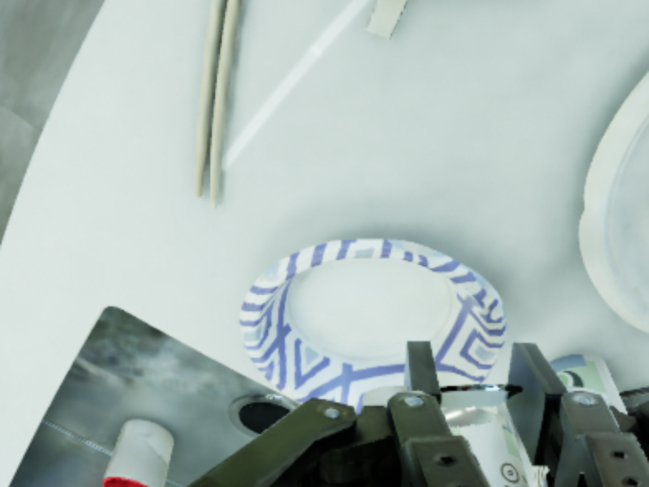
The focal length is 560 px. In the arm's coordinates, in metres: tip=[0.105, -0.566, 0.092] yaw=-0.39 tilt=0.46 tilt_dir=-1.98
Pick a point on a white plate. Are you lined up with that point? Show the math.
White plate: pixel (634, 270)
Where the gripper would land: (440, 152)
Offset right in the image: about 0.123 m
Offset up in the image: about -0.062 m
Image right, in the arm's axes = (cos(yaw), sin(yaw)) = (cos(-0.39), sin(-0.39)) = (0.925, -0.380)
Image up, in the arm's axes = (-sin(yaw), cos(yaw)) = (0.380, 0.925)
Move = offset right * image right + offset up * image up = 0.123 * (0.925, -0.380) + (-0.062) * (0.380, 0.925) = (0.090, -0.104) m
Target = tip + move = (0.105, -0.566) + (0.090, -0.104) = (0.195, -0.670) m
Length of the move = sqrt(0.090^2 + (-0.104)^2) = 0.138 m
Lined up (within 0.02 m)? 0.138 >= 0.02, so no
